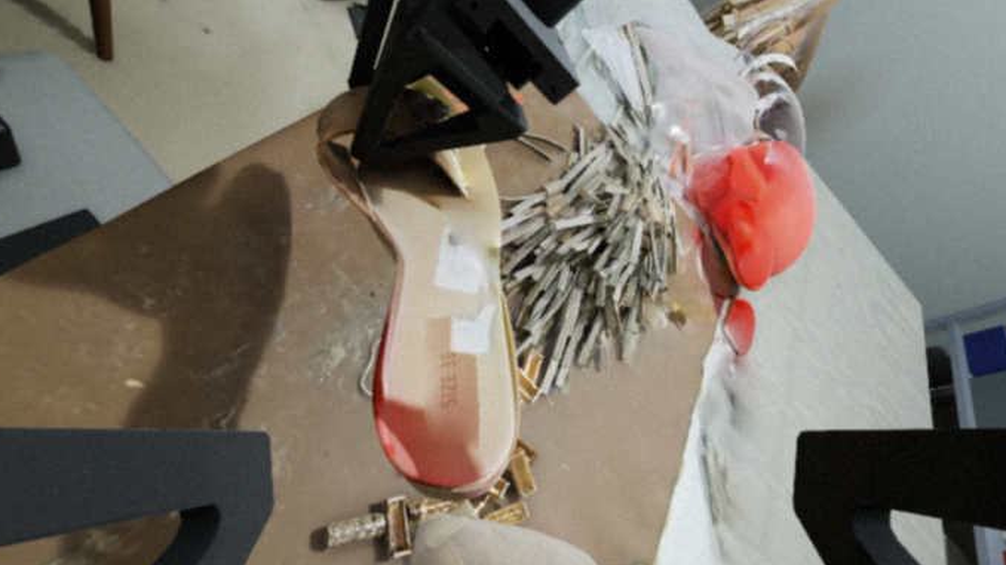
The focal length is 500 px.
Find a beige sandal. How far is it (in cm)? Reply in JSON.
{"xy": [471, 427], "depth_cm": 18.6}
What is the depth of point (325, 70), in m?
1.33
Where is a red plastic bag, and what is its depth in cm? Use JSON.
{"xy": [747, 215], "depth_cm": 66.5}
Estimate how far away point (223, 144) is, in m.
1.09
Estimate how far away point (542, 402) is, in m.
0.43
